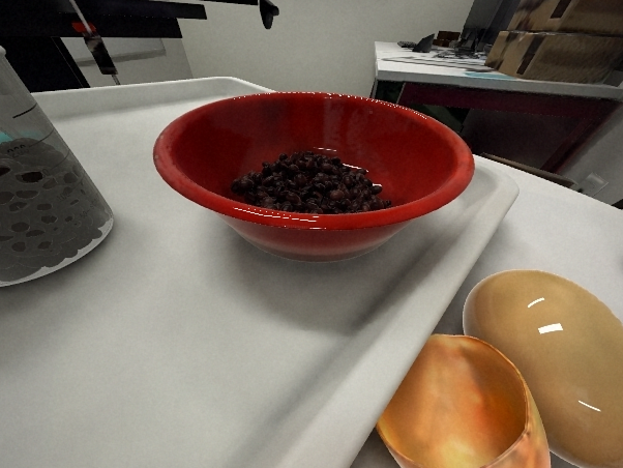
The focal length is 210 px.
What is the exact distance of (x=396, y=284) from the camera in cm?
11.0

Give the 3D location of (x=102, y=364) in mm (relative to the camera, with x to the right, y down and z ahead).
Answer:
(-83, 52, 86)

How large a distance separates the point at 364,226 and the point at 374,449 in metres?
0.079

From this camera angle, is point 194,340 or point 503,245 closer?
point 194,340

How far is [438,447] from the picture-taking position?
0.233 ft

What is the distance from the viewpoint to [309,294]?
0.108m

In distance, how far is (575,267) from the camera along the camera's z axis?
0.129m

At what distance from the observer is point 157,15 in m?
0.359

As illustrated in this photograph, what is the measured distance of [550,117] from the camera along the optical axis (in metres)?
0.894

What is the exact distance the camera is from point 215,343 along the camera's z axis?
0.092 m

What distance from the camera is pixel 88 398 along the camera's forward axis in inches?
3.10

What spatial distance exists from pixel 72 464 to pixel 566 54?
116.3 centimetres

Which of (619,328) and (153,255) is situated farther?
(153,255)

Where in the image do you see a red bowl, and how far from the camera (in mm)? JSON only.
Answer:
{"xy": [220, 143], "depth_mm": 146}

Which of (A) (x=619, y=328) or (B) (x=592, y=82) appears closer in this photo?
(A) (x=619, y=328)

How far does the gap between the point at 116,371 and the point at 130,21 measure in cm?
59.2

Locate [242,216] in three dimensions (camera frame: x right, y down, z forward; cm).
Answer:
(-2.1, -0.5, 6.6)

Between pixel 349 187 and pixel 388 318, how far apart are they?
0.098 meters
